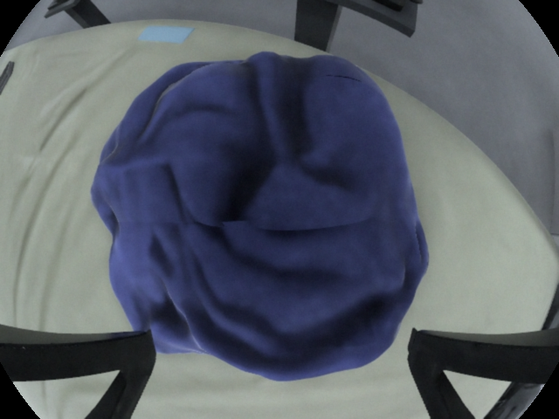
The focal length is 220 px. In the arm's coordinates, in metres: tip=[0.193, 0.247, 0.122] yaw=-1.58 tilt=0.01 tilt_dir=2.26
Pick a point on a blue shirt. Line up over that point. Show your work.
Blue shirt: pixel (309, 265)
Spot straight below the gripper: (280, 326)
Offset right in the image ≈ 0.012 m
Offset up in the image ≈ 0.029 m
Image right, in the arm's axes = (cos(yaw), sin(yaw)) = (cos(-1.58), sin(-1.58)) = (-0.009, -1.000)
Image up, in the arm's axes = (-sin(yaw), cos(yaw)) = (1.000, -0.009)
Move = offset right * image right + offset up * image up = 0.012 * (-0.009, -1.000) + 0.029 * (1.000, -0.009) = (0.029, -0.012) m
Goal = tip + move = (0.193, 0.247) + (0.029, -0.012) = (0.222, 0.235) m
Distance to move = sqrt(0.029^2 + (-0.012)^2) = 0.031 m
Lined up before the move (within 0.02 m)? 0.031 >= 0.02, so no
